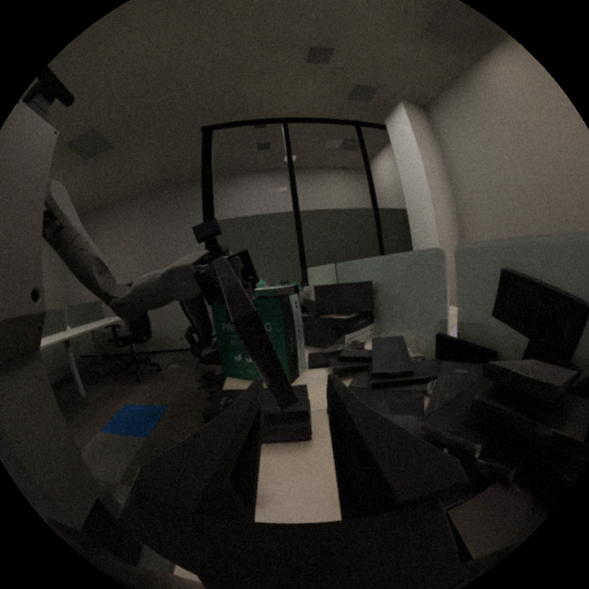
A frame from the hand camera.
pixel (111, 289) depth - 23.2 in
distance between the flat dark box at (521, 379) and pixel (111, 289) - 36.8 in
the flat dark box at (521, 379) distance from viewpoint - 5.4 in
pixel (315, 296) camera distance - 32.5 in
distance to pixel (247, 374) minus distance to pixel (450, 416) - 16.1 in
